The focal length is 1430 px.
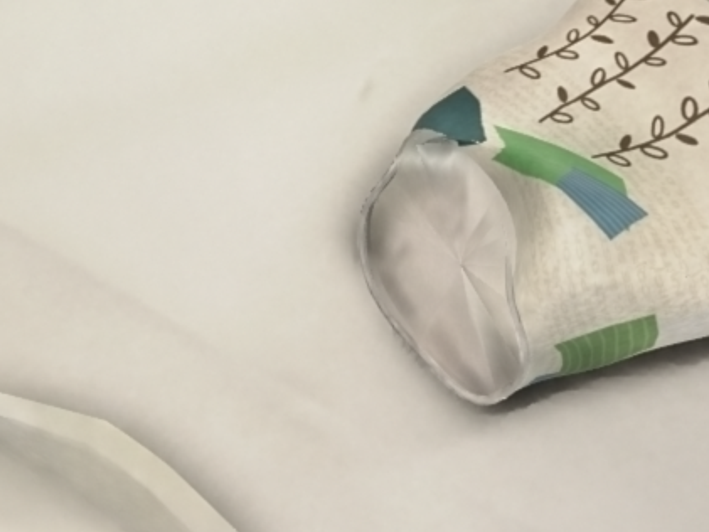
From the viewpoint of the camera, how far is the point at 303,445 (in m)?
0.353

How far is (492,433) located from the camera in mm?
359

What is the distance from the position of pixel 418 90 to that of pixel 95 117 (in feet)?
0.307

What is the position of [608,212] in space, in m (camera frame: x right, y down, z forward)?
(0.057, -0.012, 0.334)

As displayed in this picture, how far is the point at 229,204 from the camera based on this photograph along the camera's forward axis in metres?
0.389

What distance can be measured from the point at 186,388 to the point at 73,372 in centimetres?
2.9

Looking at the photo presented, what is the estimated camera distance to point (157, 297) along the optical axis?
37.1cm

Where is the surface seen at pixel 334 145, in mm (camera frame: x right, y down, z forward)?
(-6, -34, 402)

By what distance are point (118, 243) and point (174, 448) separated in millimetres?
62

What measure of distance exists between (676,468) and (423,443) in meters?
0.060

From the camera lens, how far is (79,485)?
1.107 ft

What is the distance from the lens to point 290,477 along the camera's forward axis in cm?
34.8

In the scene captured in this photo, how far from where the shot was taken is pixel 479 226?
359mm

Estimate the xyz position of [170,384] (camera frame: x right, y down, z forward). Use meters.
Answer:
(-0.046, 0.030, 0.358)

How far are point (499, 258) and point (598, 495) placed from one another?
0.061m

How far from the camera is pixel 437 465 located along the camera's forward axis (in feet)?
1.158

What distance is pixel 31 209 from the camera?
383 mm
